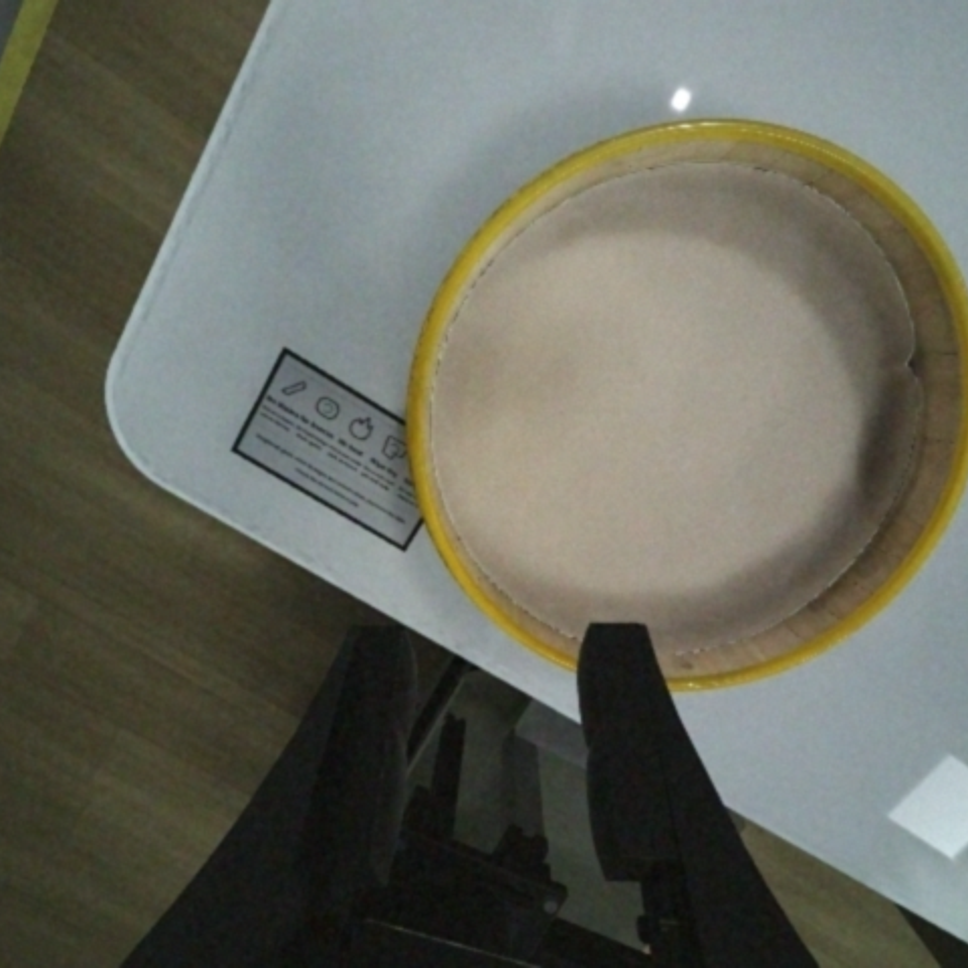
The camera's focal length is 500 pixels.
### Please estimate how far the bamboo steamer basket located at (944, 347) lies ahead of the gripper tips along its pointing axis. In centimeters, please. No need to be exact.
11cm

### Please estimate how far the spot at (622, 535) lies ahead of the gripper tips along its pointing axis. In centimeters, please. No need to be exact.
9cm

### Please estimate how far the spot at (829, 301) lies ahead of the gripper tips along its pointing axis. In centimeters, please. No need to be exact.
14cm

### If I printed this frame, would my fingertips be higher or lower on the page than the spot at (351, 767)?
higher

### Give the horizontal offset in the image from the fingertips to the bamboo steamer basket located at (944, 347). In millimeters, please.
right 166mm

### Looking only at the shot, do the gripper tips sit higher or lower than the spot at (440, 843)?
higher

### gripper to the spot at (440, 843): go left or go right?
left

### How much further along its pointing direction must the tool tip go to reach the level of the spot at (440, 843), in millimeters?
14mm

